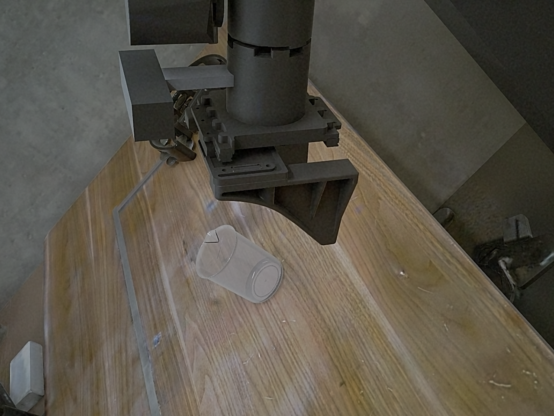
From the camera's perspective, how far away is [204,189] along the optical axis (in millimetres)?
1126

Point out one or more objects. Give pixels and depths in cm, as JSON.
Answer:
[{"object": "clear measuring cup", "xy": [214, 258], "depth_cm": 86.1}, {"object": "white flat box", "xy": [20, 384], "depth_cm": 128.2}]

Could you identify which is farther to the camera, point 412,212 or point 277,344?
point 277,344

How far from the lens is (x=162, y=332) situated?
1.00 metres

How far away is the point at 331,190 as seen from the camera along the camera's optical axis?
0.46m

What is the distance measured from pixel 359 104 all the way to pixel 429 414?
1.14 metres

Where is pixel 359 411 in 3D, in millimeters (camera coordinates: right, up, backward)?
(85, -210, -664)

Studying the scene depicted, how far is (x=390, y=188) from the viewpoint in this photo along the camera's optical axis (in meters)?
0.79

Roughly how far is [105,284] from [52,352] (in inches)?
6.79

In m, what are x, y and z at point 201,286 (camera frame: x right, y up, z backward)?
(-0.115, -0.120, -0.983)

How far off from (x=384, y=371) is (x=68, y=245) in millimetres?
976

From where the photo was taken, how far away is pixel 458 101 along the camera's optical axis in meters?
1.73

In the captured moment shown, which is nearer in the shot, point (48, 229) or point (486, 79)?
point (48, 229)

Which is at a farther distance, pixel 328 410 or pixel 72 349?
pixel 72 349

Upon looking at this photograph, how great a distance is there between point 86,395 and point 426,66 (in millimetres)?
1132

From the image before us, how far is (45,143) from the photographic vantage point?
146.1 centimetres

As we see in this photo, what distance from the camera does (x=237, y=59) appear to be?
420 mm

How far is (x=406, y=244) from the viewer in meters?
0.73
